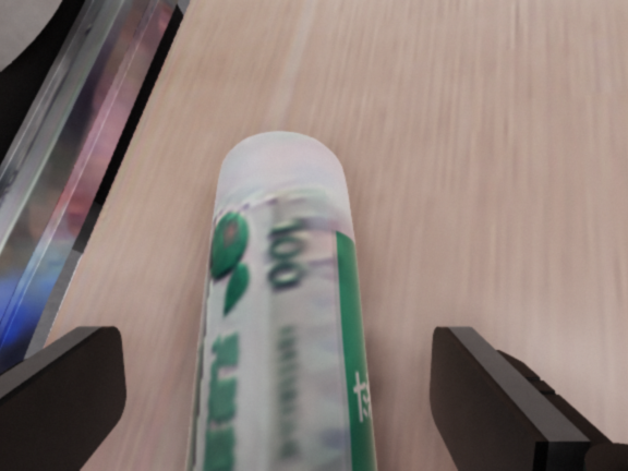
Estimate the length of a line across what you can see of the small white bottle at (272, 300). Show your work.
True span ≈ 3.6 cm
Edges: (203, 300), (360, 300)
Span in pixels = 360 - 203 = 157 px
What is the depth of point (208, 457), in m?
0.068
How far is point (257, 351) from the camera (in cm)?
7.2
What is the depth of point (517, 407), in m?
0.050
